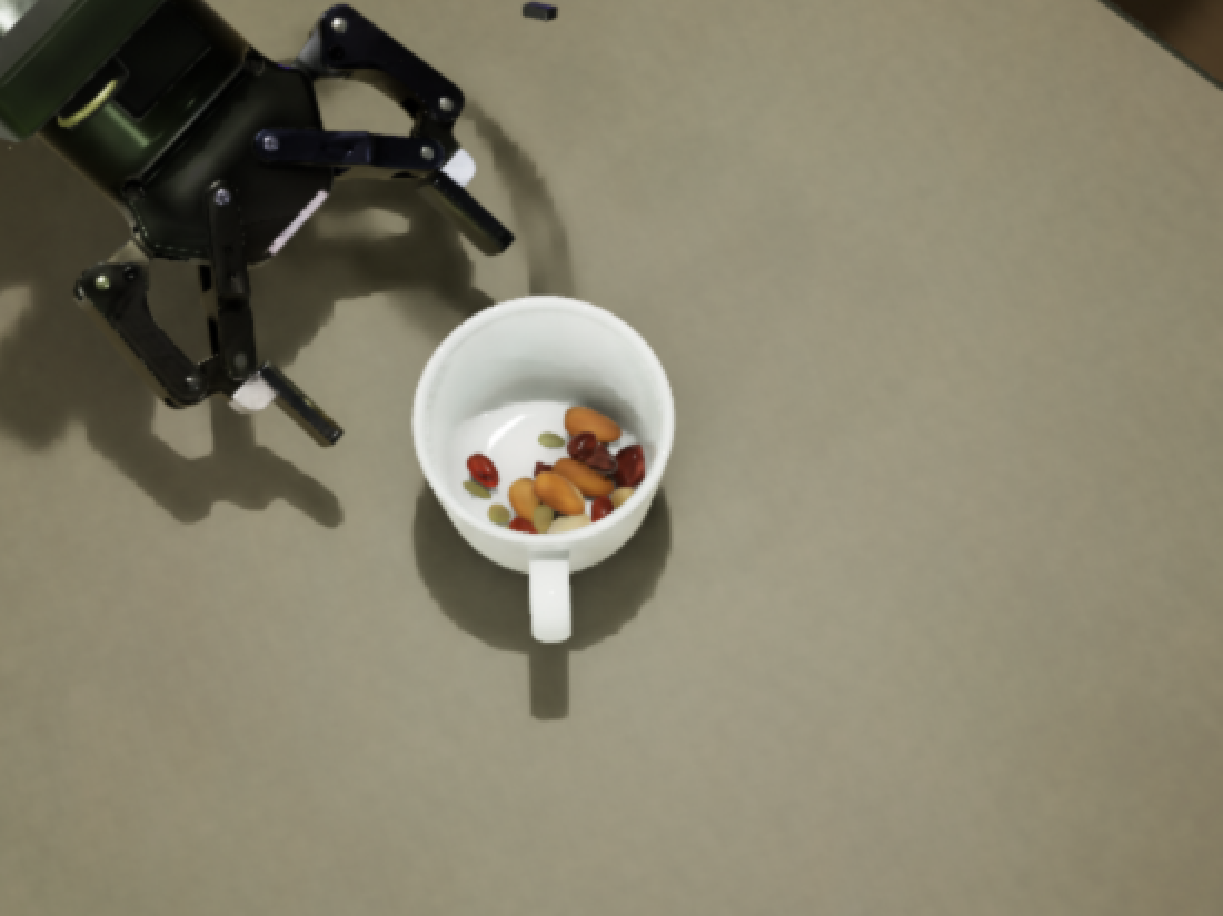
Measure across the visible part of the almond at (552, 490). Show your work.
True size ≈ 2.1 cm
Endpoints: (534, 481), (584, 506)
Size in pixels = sqrt((584 - 534)^2 + (506 - 481)^2) = 56 px
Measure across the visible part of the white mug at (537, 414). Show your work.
True size ≈ 9.5 cm
Endpoints: (469, 320), (627, 540)
Size in pixels = sqrt((627 - 469)^2 + (540 - 320)^2) = 271 px
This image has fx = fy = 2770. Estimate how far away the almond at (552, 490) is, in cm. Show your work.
Distance from the camera = focal length * true size / size in pixels = 2770 * 2.1 / 56 = 103.9 cm
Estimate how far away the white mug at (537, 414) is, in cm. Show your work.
Distance from the camera = focal length * true size / size in pixels = 2770 * 9.5 / 271 = 97.1 cm
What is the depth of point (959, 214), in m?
1.05
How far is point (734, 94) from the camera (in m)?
1.07
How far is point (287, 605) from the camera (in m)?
1.01
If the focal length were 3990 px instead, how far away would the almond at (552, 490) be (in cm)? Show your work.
Distance from the camera = focal length * true size / size in pixels = 3990 * 2.1 / 56 = 149.6 cm
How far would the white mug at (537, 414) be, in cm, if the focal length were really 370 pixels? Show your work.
Distance from the camera = focal length * true size / size in pixels = 370 * 9.5 / 271 = 13.0 cm
